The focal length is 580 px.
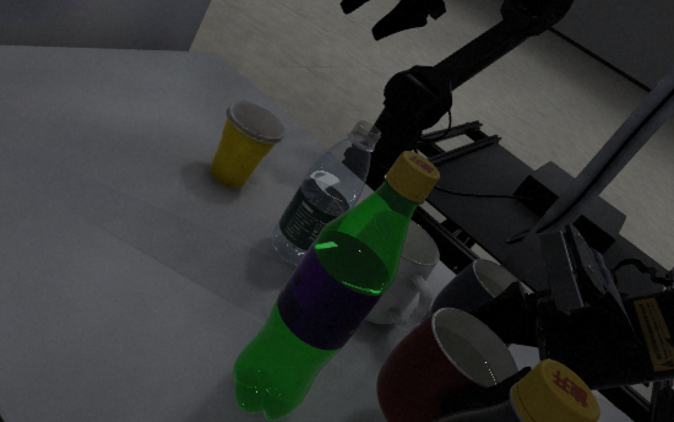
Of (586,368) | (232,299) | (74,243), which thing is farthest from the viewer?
(232,299)

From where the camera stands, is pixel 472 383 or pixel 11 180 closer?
pixel 472 383

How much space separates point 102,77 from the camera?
73.7cm

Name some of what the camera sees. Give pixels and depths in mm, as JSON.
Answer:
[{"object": "inner yellow cup", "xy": [264, 129], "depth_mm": 710}, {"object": "green soda bottle", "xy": [276, 379], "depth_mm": 446}]

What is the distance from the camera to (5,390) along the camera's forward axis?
15.25 inches

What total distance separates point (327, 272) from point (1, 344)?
0.235 m

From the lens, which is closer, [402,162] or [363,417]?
[402,162]

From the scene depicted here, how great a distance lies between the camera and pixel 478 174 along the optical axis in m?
1.370

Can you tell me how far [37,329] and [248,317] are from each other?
0.186m

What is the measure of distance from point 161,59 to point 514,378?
0.687 m

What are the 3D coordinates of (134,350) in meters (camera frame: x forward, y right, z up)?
(0.462, -0.160, -0.107)

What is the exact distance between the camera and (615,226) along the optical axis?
4.463ft

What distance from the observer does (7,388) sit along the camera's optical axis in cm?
38.9

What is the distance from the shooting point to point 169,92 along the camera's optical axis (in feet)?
2.623

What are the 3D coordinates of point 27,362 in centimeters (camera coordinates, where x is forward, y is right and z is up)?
(40.9, -21.7, -10.4)

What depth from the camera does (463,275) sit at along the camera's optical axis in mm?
670

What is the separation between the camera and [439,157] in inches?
50.77

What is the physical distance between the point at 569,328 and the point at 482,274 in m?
0.272
